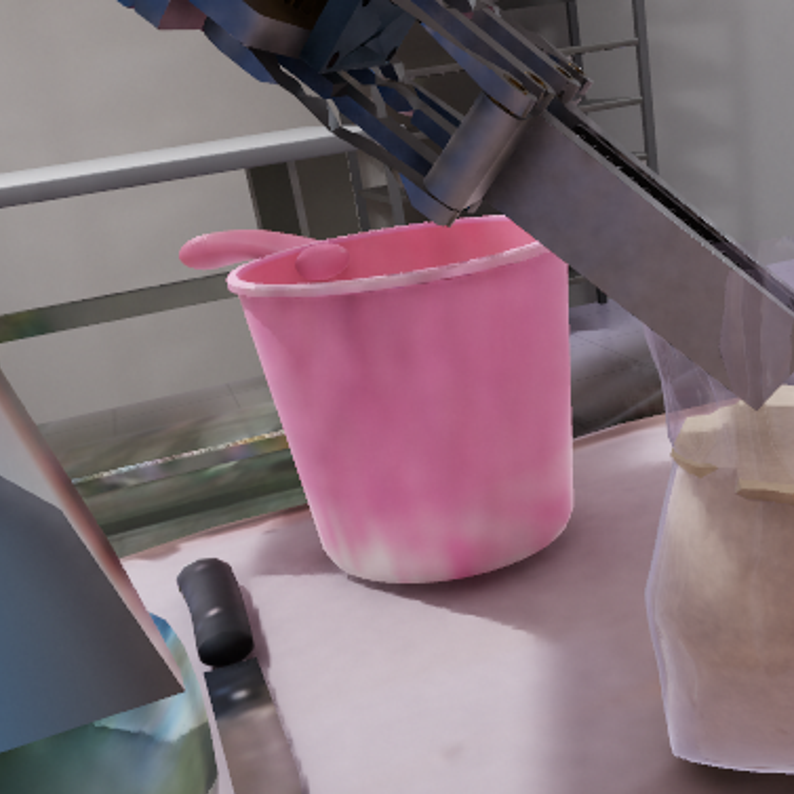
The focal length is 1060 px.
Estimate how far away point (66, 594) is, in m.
0.115
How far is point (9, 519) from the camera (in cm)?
11.1
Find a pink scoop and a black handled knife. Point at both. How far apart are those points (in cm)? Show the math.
Pink scoop: at (392, 397), depth: about 40.3 cm
Black handled knife: at (251, 763), depth: about 33.6 cm
Gap in the image plane: about 12.9 cm
Depth gap = 40.3 - 33.6 = 6.7 cm
Distance = sqrt(gap in the image plane^2 + depth gap^2) = sqrt(12.9^2 + 6.7^2) = 14.5 cm
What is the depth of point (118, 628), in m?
0.118
